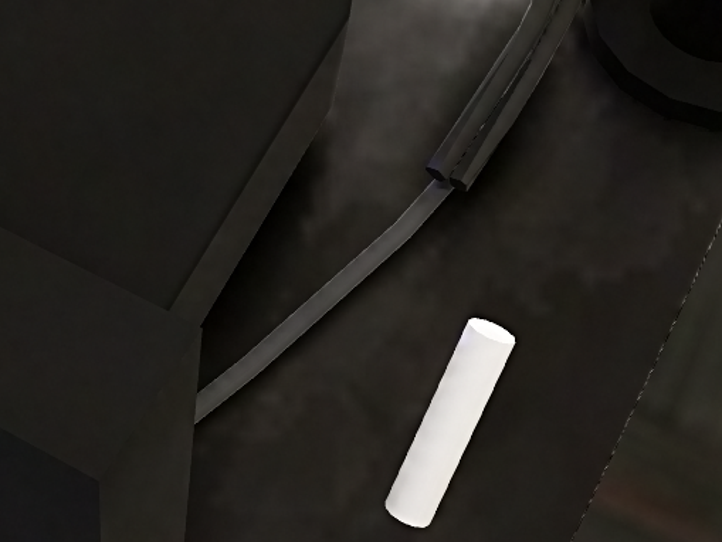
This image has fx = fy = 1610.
The image puts pixel (583, 54) at a depth of 41.1 centimetres.
The direct distance between pixel (145, 339) and pixel (492, 345) works out to 10.2 centimetres.
From where the picture was taken, pixel (492, 345) is about 31.8 centimetres away.
In this photo, of pixel (92, 302) and pixel (695, 214), the more distant one is pixel (695, 214).
